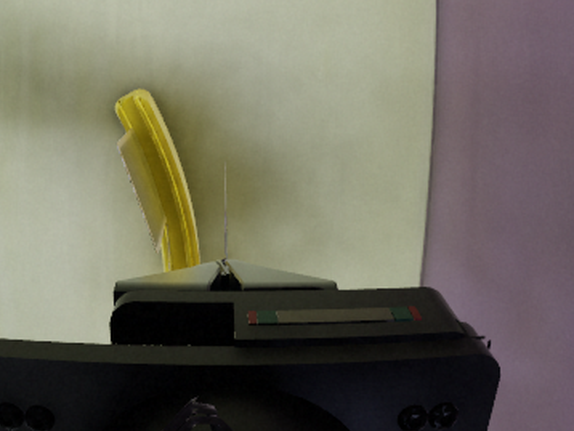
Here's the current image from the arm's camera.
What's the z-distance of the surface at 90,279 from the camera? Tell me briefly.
From the lens, the surface at 90,279 is about 427 mm away.
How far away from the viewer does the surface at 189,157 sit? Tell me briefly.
The camera is separated from the surface at 189,157 by 419 mm.
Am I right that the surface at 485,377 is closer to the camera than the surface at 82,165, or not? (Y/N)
Y.
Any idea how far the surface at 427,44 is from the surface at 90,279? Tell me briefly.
A string stretched from the surface at 427,44 to the surface at 90,279 would measure 289 mm.
